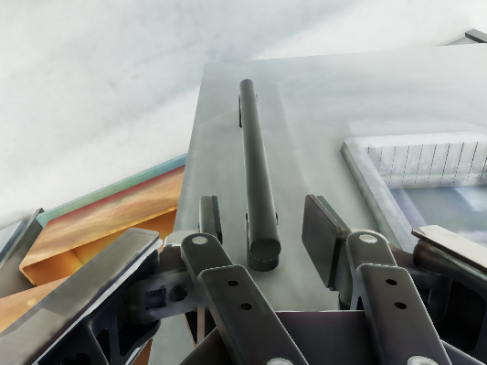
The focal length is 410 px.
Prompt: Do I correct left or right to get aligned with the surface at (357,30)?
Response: right

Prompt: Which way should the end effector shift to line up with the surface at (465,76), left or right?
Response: right

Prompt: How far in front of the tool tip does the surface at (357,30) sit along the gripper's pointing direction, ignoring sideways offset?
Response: 39.5 cm

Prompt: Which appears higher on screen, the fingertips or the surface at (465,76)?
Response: the surface at (465,76)

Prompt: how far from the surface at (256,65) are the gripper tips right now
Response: 34.2 cm

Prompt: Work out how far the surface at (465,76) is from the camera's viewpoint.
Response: 38.6 cm

